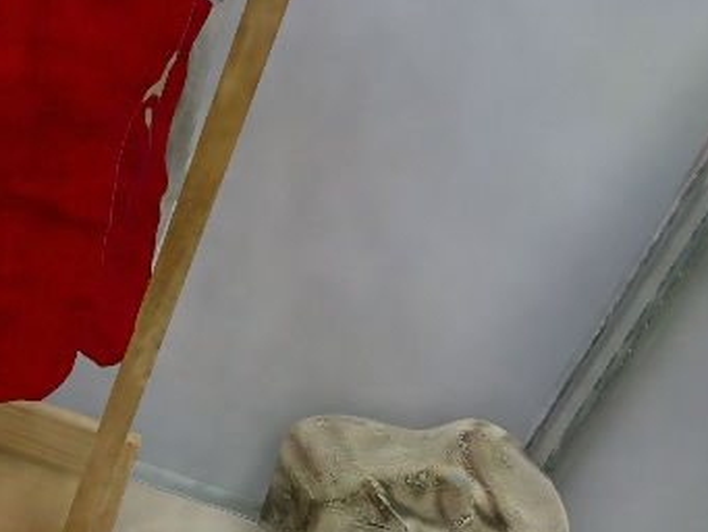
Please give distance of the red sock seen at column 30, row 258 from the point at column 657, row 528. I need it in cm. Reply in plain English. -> Measured point to point, the red sock seen at column 30, row 258 and the point at column 657, row 528 are 41.4 centimeters apart.
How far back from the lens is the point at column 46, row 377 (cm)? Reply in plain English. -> Along the camera's viewing axis, the point at column 46, row 377 is 33.0 centimeters out.
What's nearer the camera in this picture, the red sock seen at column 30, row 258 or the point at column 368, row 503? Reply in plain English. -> Of the point at column 368, row 503 and the red sock seen at column 30, row 258, the one nearer the lens is the red sock seen at column 30, row 258.
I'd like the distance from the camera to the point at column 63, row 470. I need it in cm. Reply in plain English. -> The camera is separated from the point at column 63, row 470 by 61.4 centimeters.
